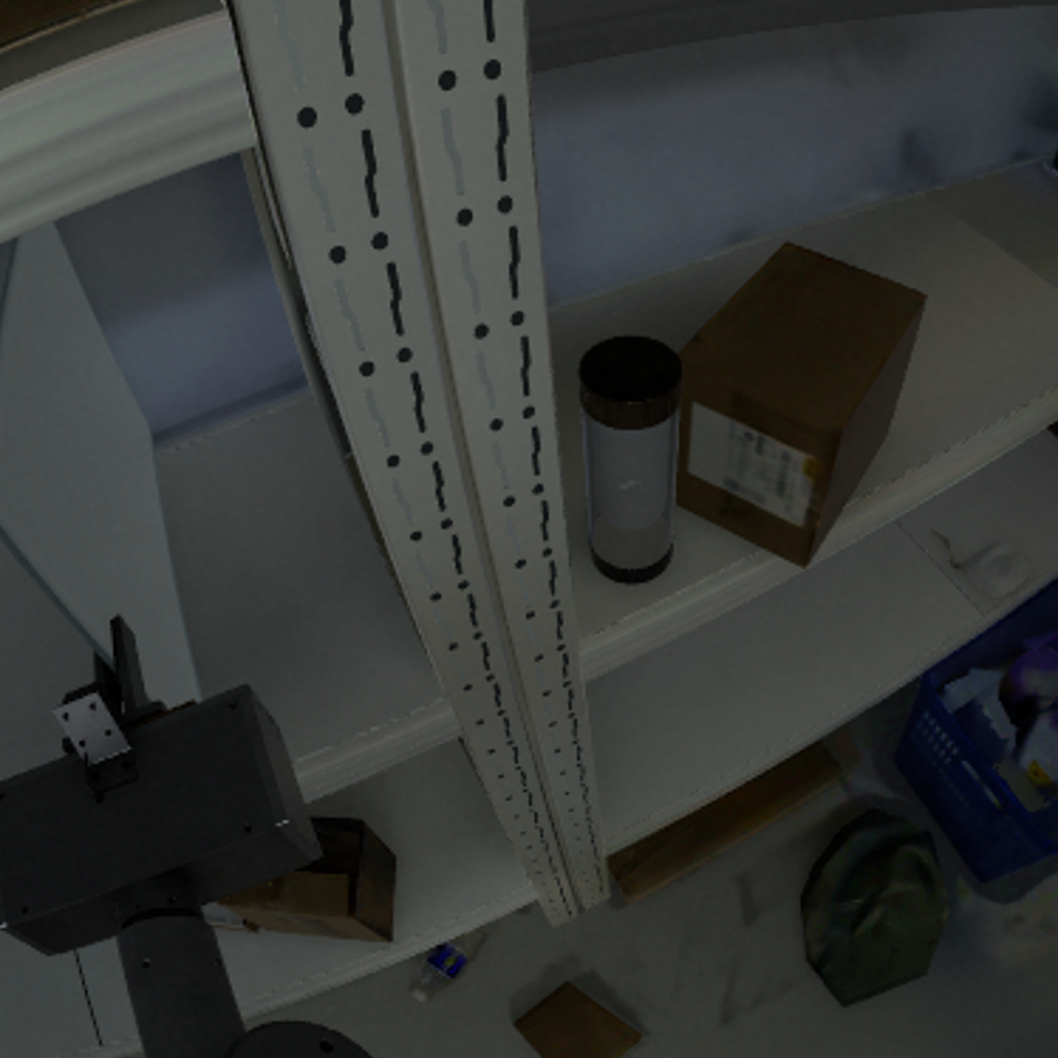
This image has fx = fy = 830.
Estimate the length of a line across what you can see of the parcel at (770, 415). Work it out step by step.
True size ≈ 24.4 cm
Opposite edges: (716, 526), (847, 263)
Apparent size = √((847 - 716)² + (526 - 263)²) = 294 px
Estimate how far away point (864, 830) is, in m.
1.254
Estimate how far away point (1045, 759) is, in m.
1.197
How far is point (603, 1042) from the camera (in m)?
1.016
